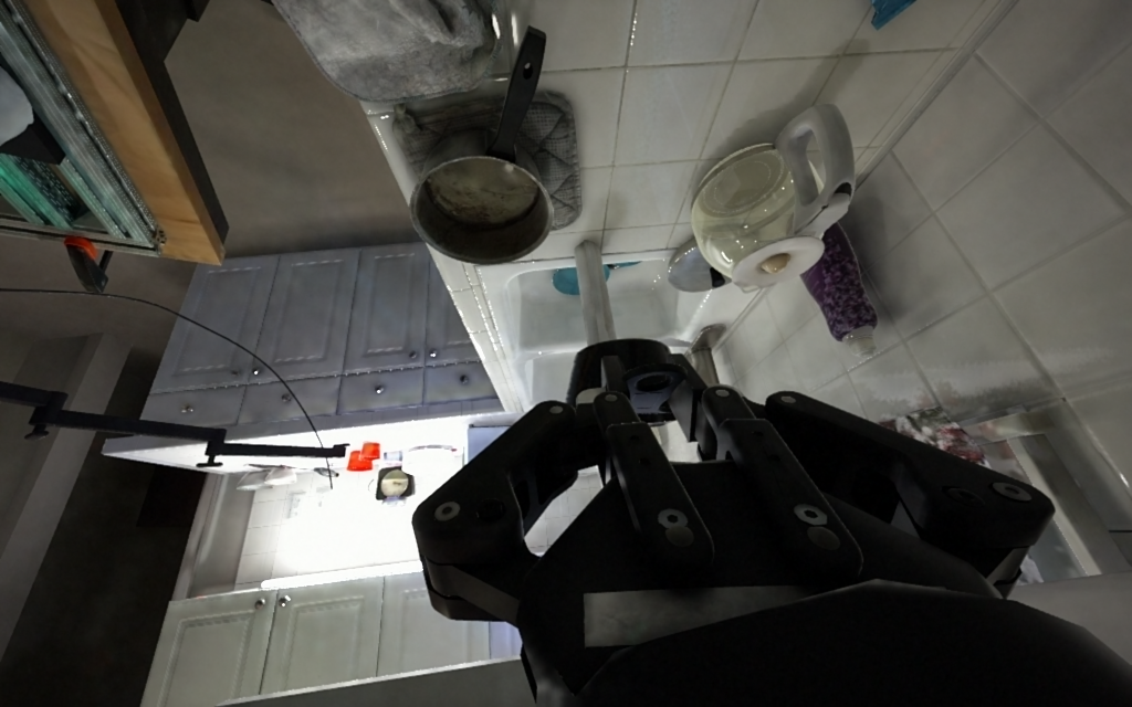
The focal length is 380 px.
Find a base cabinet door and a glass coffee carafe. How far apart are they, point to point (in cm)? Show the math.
Base cabinet door: at (389, 273), depth ≈ 162.3 cm
Glass coffee carafe: at (758, 203), depth ≈ 42.5 cm
Gap across the image ≈ 98.7 cm
Depth gap = 162.3 - 42.5 = 119.8 cm
Distance = sqrt(gap across the image^2 + depth gap^2) = sqrt(98.7^2 + 119.8^2) = 155.2 cm
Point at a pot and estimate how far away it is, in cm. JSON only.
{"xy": [474, 177], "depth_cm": 45.7}
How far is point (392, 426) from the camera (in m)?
1.36
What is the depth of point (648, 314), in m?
1.03
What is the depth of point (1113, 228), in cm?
30.7
